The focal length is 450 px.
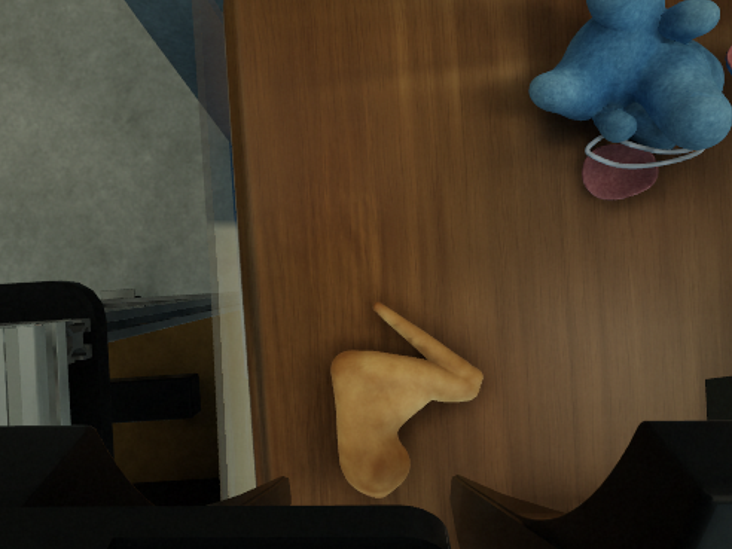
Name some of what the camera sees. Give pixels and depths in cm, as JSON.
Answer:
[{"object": "toy chicken wing", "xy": [374, 405], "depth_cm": 16.5}, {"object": "blue plush toy", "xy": [644, 85], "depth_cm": 15.7}]

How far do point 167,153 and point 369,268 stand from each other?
804mm

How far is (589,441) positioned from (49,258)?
38.59 inches

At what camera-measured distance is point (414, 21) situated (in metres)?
0.186

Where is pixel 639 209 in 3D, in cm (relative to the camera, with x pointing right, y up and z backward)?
(11.3, 2.7, -18.4)

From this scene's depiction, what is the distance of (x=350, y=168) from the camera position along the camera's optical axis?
0.613ft

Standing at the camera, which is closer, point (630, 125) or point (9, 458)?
point (9, 458)

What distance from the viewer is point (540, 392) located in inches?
7.28

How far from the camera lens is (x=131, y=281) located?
85.6 centimetres

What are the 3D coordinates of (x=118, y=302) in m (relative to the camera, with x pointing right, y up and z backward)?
(-0.390, -0.044, -0.702)

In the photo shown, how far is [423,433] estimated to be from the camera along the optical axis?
0.186 m

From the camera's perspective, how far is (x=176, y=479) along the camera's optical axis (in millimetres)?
687

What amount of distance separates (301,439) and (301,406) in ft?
0.045

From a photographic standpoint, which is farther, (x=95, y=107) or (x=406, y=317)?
(x=95, y=107)

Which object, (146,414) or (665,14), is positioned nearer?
(665,14)

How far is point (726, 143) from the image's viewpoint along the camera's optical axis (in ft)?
0.602

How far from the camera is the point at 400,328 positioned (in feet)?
0.583
